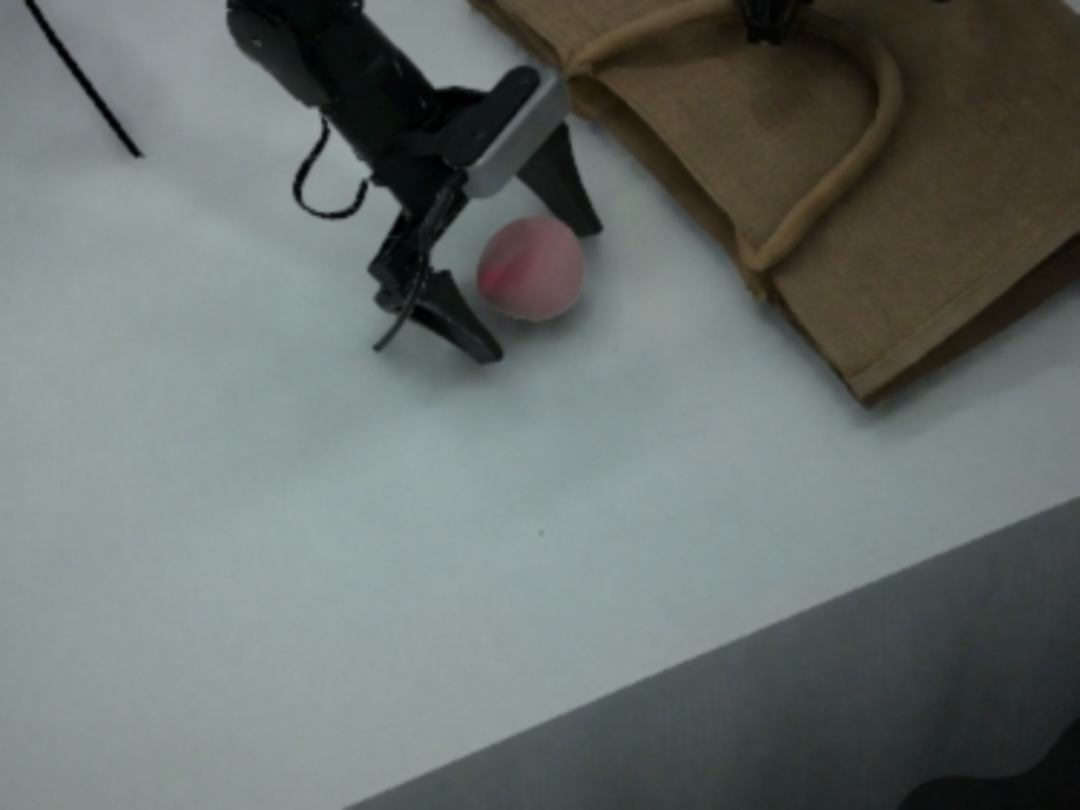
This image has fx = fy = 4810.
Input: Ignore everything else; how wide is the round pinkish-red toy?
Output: 6cm.
